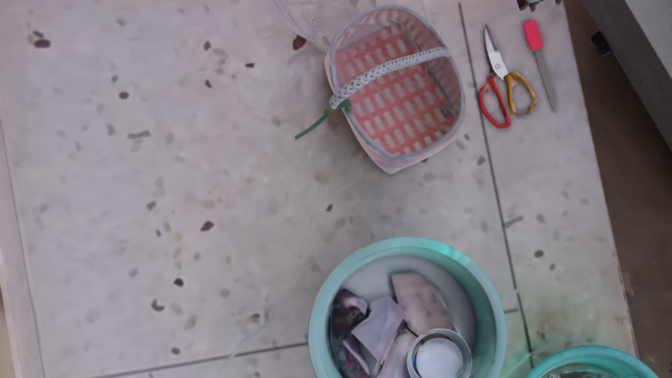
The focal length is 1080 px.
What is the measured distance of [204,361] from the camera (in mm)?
2092

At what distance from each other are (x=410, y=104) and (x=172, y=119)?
467 millimetres

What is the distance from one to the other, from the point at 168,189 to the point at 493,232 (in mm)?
639

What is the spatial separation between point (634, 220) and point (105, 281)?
106.2 centimetres

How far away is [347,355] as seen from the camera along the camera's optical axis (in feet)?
6.309

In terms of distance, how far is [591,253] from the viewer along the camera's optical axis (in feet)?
6.914

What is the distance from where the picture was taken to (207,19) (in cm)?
212.7

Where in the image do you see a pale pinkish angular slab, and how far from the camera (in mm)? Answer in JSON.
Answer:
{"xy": [430, 304], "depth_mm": 1917}

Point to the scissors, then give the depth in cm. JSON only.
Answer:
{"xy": [495, 60], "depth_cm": 211.9}

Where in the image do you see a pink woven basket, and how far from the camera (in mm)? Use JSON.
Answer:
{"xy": [400, 123], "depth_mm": 2106}

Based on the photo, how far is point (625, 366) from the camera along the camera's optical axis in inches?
79.35

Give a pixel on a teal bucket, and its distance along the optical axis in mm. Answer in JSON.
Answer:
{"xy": [493, 339], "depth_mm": 1822}

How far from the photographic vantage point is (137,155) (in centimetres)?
211.2

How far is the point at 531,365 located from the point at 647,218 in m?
0.390

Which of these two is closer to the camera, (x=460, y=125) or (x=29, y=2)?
(x=460, y=125)

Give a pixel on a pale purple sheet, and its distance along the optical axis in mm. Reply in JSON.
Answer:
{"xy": [377, 337], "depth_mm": 1900}

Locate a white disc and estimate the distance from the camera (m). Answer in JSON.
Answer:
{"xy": [443, 355], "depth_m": 1.888}

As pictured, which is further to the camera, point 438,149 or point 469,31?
point 469,31

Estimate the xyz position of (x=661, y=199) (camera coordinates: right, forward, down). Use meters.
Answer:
(0.659, 2.191, 0.021)

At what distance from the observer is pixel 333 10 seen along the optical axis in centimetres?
212.9

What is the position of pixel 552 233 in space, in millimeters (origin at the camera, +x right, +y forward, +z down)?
(423, 2109, 88)

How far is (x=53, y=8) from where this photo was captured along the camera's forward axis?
6.977ft
